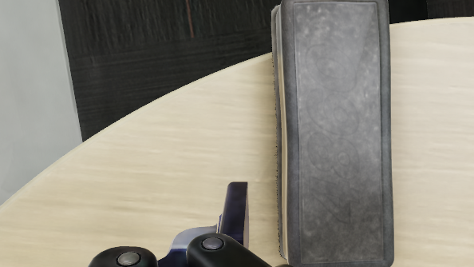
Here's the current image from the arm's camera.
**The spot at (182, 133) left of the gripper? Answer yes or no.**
yes

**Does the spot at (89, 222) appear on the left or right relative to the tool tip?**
left

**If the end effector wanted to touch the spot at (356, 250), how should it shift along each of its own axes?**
right by 0.6 centimeters, then down by 4.2 centimeters, then forward by 3.0 centimeters

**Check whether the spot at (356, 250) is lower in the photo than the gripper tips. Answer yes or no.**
yes

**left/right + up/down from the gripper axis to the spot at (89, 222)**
left by 12.3 centimeters, then down by 4.3 centimeters

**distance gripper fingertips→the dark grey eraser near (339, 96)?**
5.6 centimeters

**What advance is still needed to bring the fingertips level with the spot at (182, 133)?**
7.4 centimeters

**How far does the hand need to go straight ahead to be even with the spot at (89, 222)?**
6.0 centimeters

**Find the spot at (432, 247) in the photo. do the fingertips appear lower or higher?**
higher

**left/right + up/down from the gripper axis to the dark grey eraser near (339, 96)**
left by 0.2 centimeters, then up by 2.3 centimeters

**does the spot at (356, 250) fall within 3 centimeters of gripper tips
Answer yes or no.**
no

